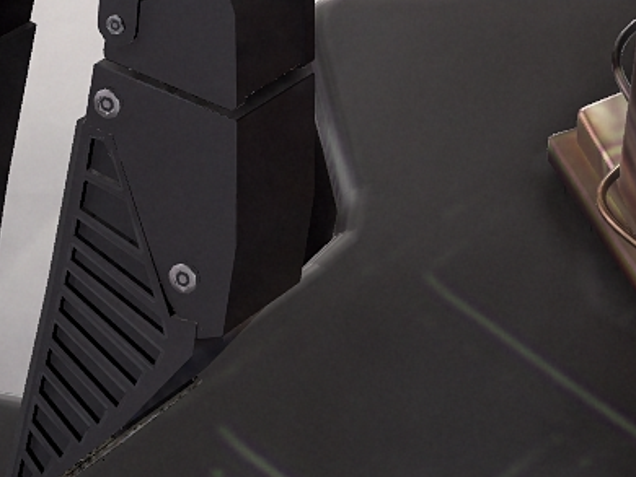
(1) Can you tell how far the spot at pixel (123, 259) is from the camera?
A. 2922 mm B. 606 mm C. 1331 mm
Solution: B
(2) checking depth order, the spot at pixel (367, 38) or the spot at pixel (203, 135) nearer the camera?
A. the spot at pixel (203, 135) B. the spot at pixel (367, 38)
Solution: A
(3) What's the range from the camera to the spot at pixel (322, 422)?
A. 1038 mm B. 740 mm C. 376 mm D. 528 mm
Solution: B
